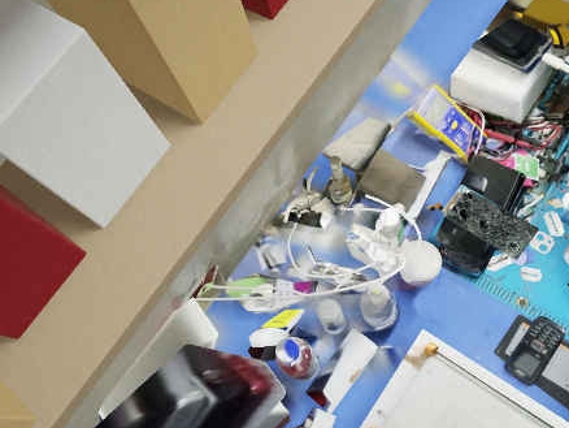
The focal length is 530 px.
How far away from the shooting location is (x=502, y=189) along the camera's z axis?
38.30 inches

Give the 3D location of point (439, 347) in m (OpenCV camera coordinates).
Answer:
(0.234, 0.203, 0.833)

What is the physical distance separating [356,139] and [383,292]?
0.288 meters

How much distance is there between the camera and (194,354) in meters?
0.755

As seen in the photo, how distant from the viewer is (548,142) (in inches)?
40.02

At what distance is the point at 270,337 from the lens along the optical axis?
86.4 cm

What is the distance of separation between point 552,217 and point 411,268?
0.284 metres

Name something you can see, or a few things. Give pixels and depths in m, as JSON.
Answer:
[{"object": "dark grey rectangular slab", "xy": [383, 186], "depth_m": 1.024}, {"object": "shattered phone screen", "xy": [512, 242], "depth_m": 0.930}, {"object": "clear bottle", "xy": [370, 299], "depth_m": 0.843}]

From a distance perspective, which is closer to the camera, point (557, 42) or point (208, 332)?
point (208, 332)

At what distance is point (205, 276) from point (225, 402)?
0.270 metres

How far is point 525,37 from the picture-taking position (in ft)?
3.149

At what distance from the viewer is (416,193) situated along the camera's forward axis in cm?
103.6

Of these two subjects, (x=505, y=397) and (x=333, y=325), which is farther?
(x=333, y=325)

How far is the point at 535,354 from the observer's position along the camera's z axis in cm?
88.9

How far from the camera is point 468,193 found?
97.7 centimetres

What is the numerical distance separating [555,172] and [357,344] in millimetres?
475

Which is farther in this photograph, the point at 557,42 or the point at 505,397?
the point at 557,42

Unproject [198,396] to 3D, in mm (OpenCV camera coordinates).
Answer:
(-119, 249, 733)
